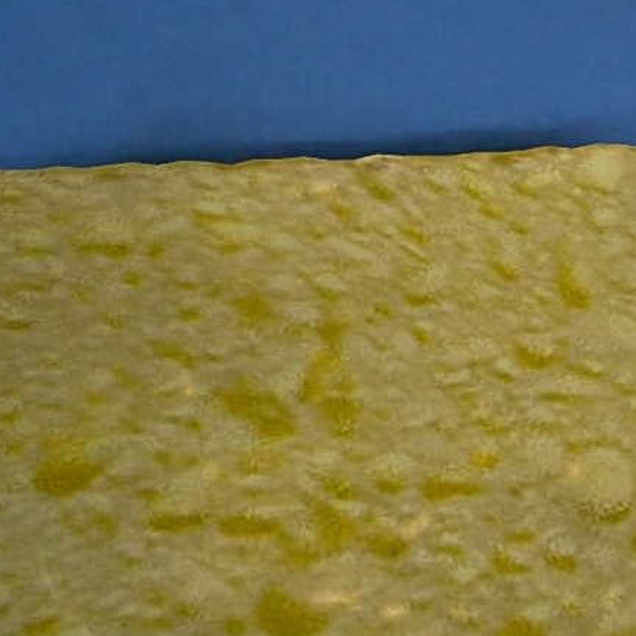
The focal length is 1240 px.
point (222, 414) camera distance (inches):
4.4
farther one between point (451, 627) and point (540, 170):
point (540, 170)
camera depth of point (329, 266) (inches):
4.8
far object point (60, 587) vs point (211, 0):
point (211, 0)
